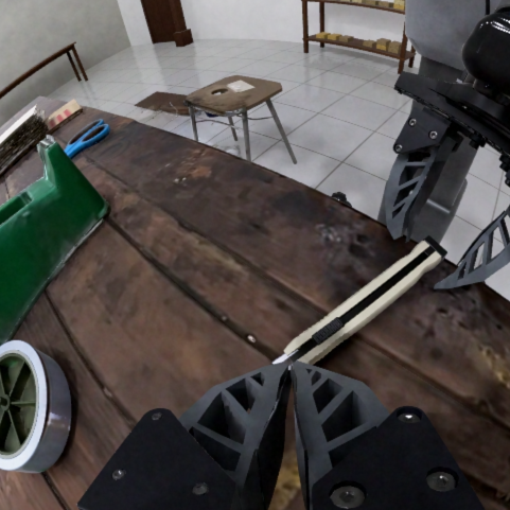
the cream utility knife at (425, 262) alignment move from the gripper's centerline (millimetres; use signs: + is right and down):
[90, -38]
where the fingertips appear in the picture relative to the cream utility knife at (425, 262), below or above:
below
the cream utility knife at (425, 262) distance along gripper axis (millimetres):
78
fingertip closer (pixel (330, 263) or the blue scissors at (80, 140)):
pixel (330, 263)
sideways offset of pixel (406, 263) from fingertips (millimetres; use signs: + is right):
75
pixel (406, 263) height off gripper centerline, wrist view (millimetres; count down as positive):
-37
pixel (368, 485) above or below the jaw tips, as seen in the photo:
below
